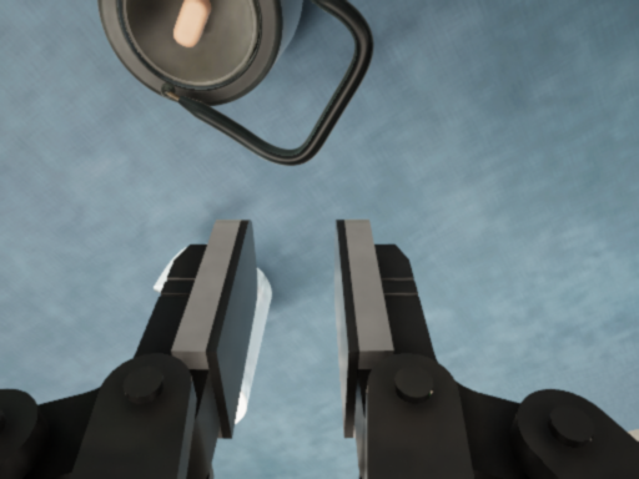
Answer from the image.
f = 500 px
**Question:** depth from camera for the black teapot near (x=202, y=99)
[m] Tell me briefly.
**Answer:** 0.236 metres.

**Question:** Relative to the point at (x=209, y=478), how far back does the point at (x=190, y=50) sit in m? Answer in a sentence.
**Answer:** It's 0.152 metres deeper.

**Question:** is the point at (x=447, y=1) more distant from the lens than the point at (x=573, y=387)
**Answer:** no

